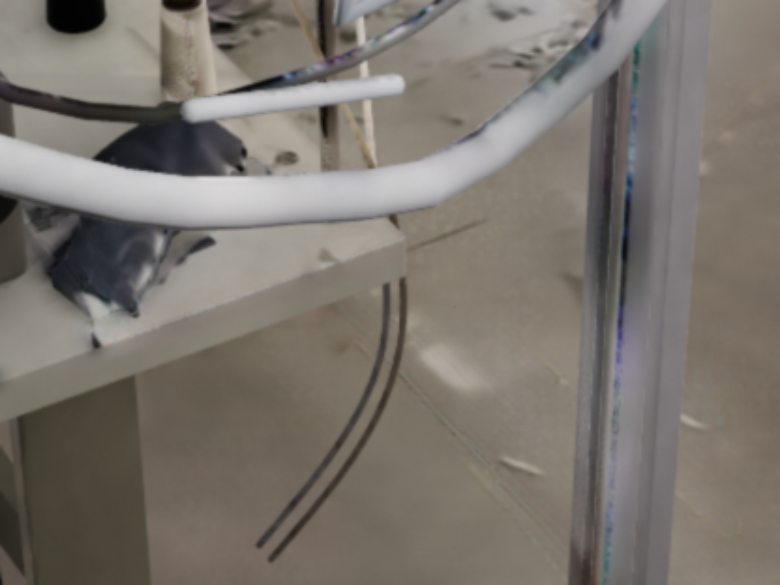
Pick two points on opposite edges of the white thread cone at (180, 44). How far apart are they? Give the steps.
Real span ≈ 4.4 cm
Endpoints: (159, 44), (211, 44)
Span in pixels = 211 − 159 = 52 px
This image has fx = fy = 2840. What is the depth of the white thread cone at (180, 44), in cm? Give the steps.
Distance from the camera = focal length × real span / span in pixels = 2840 × 4.4 / 52 = 240.3 cm
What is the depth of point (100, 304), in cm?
221.9
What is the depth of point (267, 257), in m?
2.282
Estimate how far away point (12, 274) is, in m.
2.252
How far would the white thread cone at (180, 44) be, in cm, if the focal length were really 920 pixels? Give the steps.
Distance from the camera = focal length × real span / span in pixels = 920 × 4.4 / 52 = 77.8 cm
